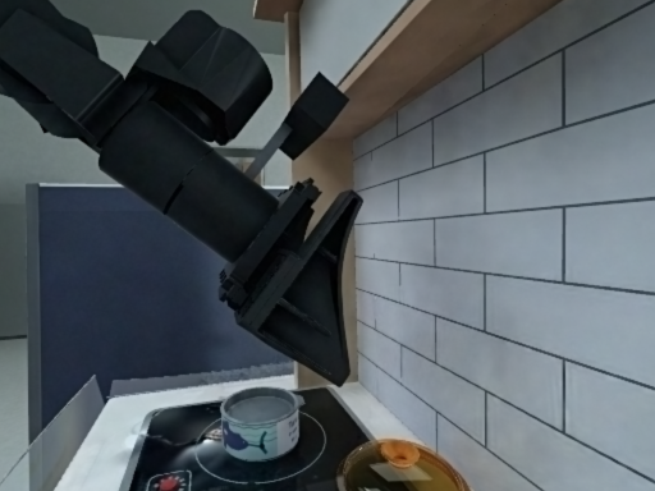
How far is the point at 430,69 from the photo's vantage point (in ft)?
0.785

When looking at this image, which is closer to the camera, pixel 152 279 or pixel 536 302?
pixel 536 302

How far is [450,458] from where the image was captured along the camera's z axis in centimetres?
26.3

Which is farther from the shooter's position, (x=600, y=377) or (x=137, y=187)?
(x=137, y=187)

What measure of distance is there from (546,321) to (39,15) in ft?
1.008

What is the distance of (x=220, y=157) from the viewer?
220 mm

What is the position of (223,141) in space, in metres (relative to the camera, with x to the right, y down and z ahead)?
(-0.077, -0.076, 0.245)

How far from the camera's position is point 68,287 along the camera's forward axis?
476 mm

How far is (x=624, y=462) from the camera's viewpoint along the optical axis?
0.521 feet

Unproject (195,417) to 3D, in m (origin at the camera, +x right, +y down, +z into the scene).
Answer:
(-0.127, 0.164, 0.316)

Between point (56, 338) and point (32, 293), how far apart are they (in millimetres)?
73

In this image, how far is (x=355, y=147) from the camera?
402 mm

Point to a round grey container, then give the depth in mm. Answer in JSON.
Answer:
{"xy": [259, 426], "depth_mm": 257}

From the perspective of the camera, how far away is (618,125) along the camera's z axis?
0.157 m

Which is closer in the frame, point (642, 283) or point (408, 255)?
point (642, 283)

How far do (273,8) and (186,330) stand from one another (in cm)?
45.6

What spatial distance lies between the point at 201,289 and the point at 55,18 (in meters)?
0.423

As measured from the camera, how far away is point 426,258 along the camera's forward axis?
0.928 feet

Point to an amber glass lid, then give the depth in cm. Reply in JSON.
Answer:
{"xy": [386, 485], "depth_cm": 21.5}
